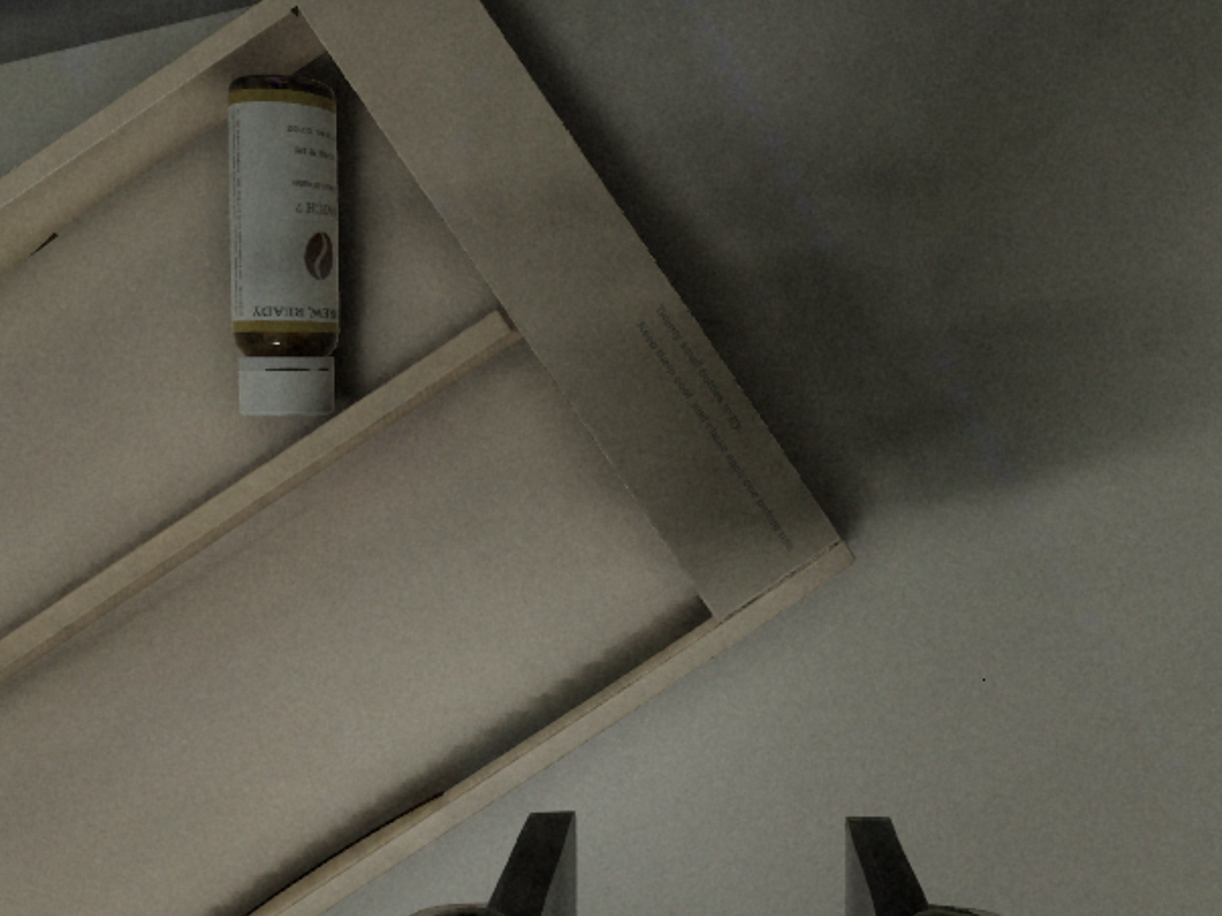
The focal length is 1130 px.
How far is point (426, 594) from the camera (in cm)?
28.9
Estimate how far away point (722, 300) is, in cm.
28.8
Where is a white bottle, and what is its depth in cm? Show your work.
Location: (280, 118)
Opposite edges: (281, 75), (286, 370)
Apparent size = sqrt((286 - 281)^2 + (370 - 75)^2) = 295 px
Physical size ≈ 6.7 cm
Distance from the camera = focal length * physical size / apparent size = 1130 * 6.7 / 295 = 25.7 cm
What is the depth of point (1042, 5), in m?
0.287
